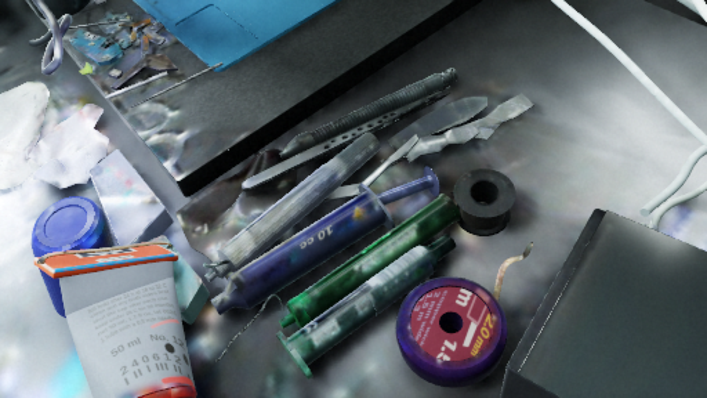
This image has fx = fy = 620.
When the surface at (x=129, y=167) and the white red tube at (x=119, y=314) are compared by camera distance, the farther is the surface at (x=129, y=167).
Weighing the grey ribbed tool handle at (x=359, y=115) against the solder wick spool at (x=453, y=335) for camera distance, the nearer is the solder wick spool.
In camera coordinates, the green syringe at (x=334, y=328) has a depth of 28.1 cm.
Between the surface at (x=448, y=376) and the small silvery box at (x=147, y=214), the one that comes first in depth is the surface at (x=448, y=376).
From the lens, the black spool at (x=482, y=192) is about 32.2 cm away.
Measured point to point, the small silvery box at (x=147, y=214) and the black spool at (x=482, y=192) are 17.9 cm apart.
